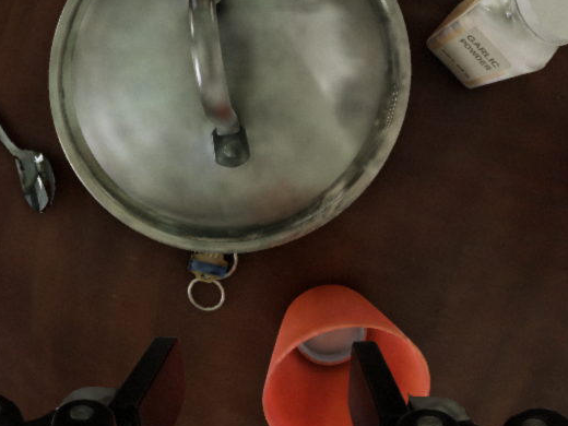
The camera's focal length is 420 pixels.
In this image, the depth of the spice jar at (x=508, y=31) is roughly 15cm.
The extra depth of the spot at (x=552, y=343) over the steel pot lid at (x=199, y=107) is 7cm.
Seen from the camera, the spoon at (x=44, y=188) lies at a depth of 23cm.
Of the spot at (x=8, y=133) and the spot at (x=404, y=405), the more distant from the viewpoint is the spot at (x=8, y=133).
